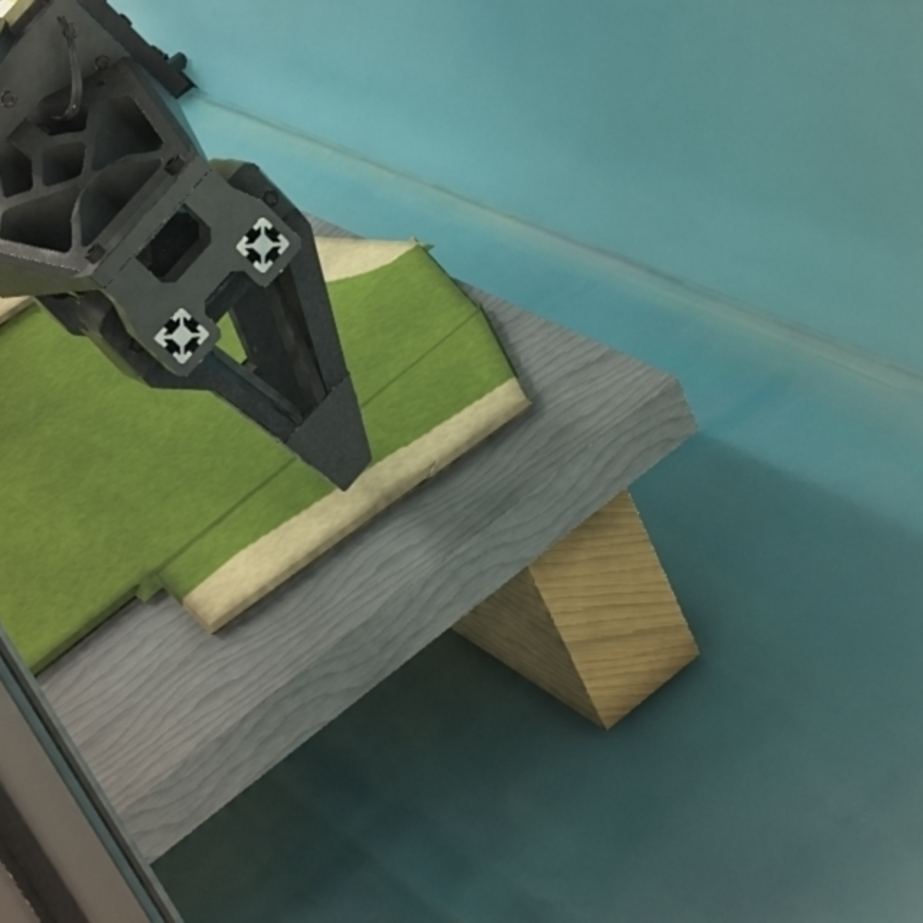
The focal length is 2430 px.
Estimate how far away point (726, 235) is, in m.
0.913
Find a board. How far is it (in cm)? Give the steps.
Location: (527, 567)
Endpoints: (212, 814), (670, 374)
Apparent size = √((670 - 212)² + (814 - 374)²) = 635 px
Physical size ≈ 18.2 cm
Distance = focal length · physical size / apparent size = 2430 · 18.2 / 635 = 69.6 cm
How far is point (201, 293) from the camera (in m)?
0.595
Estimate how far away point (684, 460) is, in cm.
85.0
